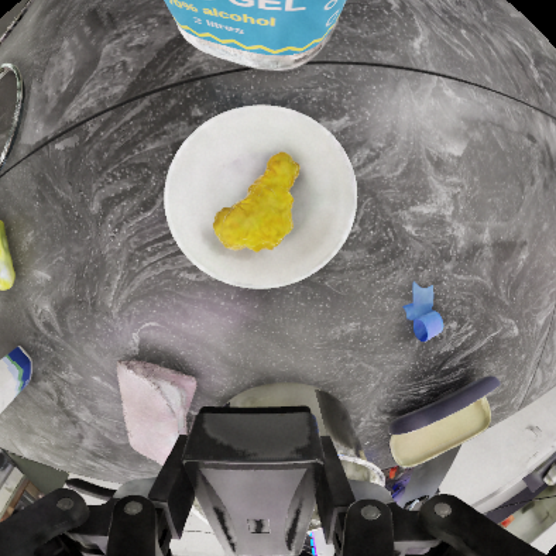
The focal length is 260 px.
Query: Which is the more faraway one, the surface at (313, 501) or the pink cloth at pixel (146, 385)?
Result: The pink cloth at pixel (146, 385).
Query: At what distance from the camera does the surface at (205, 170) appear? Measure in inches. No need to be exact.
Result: 7 inches.
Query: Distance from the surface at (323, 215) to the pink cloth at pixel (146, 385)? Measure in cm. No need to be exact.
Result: 21 centimeters.
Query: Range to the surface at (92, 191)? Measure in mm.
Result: 184 millimeters.
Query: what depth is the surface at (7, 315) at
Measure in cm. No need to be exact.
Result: 21 centimeters.
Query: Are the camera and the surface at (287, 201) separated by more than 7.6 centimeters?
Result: Yes.
